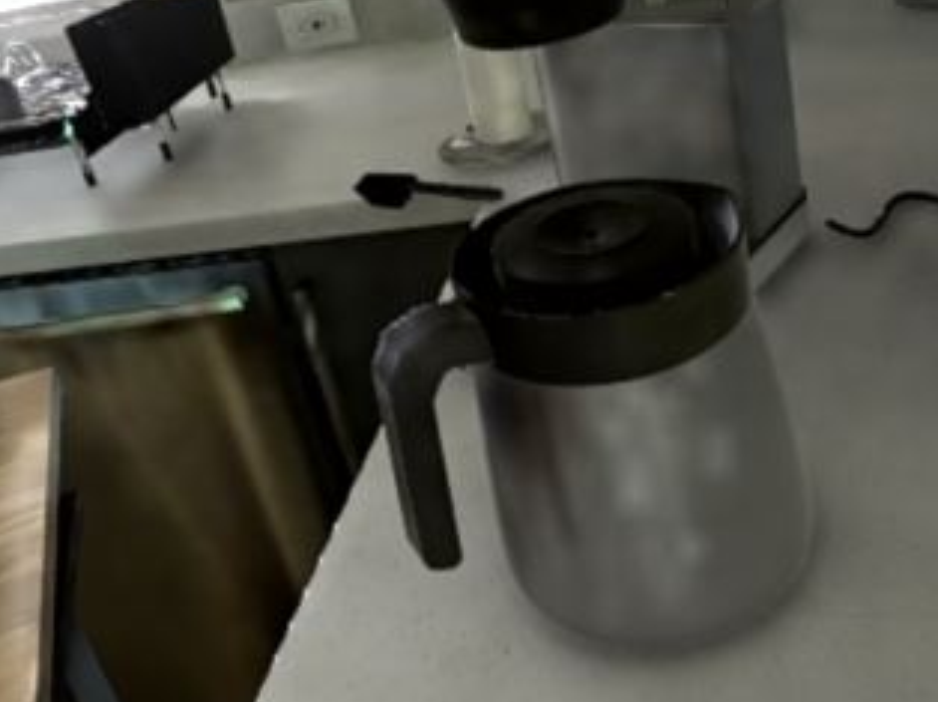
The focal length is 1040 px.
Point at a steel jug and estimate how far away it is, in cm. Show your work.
Pixel: (673, 479)
Endpoints: (395, 472), (779, 377)
Size in pixels = √((779 − 395)² + (472 − 377)²) = 396 px
True size ≈ 17.4 cm
Depth = focal length × true size ÷ size in pixels = 1040 × 17.4 ÷ 396 = 45.7 cm
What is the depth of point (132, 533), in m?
1.33
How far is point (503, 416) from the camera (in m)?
0.46
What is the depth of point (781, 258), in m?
0.74
